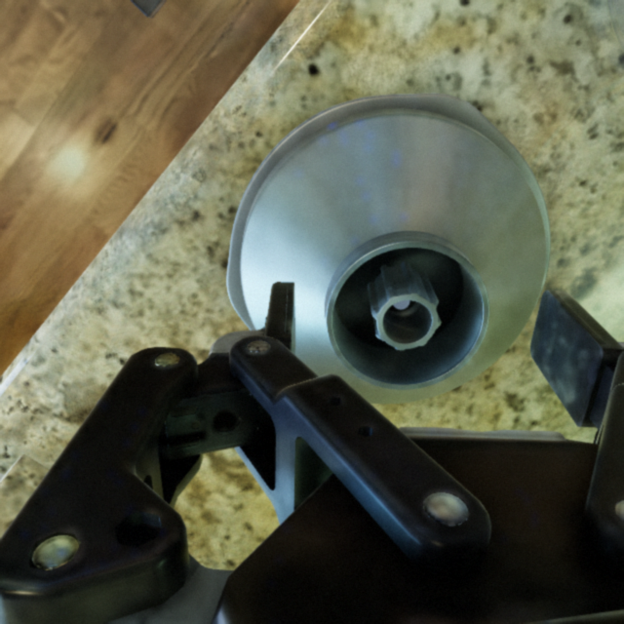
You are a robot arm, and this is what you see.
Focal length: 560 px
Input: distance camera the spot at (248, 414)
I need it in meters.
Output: Somewhere near 0.118 m.
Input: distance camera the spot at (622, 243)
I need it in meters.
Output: Somewhere near 0.266 m.
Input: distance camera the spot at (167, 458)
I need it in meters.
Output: Somewhere near 0.117 m.
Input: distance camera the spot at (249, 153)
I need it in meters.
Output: Somewhere near 0.251 m.
